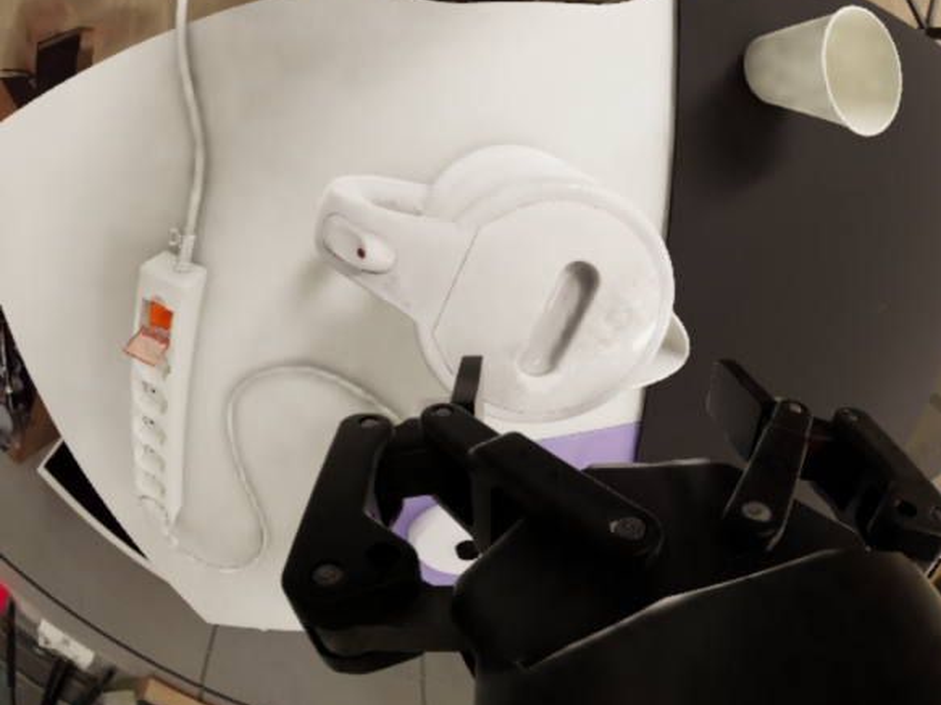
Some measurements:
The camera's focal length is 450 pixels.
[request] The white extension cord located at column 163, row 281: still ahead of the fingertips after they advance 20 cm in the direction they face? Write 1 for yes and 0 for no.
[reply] 0
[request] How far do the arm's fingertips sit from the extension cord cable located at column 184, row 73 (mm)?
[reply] roughly 342 mm
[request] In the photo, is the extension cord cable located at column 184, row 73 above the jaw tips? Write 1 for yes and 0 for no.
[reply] 1
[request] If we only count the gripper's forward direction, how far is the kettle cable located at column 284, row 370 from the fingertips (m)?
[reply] roughly 0.17 m
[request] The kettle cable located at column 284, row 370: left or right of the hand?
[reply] left
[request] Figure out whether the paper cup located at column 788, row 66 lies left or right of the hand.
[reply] right
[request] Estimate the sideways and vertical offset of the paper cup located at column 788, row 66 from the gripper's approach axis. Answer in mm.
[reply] right: 157 mm, then up: 162 mm
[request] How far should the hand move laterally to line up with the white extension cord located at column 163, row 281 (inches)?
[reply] left: 12 in
